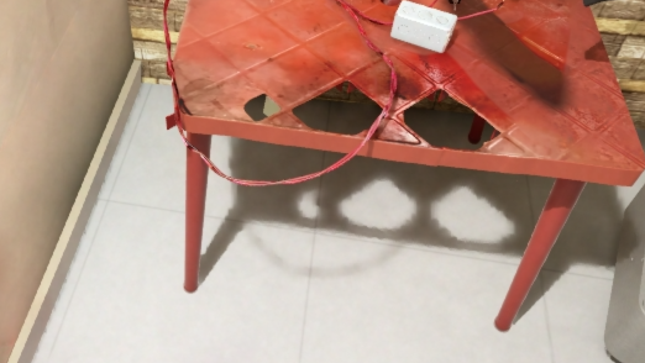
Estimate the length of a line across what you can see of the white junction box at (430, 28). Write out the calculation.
True span ~ 11.0 cm
Edges: (394, 17), (451, 35)
Apparent span = sqrt((451 - 394)**2 + (35 - 17)**2) = 60 px
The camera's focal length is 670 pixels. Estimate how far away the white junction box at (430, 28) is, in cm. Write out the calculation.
Depth = focal length * true span / apparent span = 670 * 11.0 / 60 = 122.8 cm
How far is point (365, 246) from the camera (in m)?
1.838
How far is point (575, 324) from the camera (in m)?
1.682
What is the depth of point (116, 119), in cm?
201.0
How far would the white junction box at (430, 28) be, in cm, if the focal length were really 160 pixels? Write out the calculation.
Depth = focal length * true span / apparent span = 160 * 11.0 / 60 = 29.3 cm
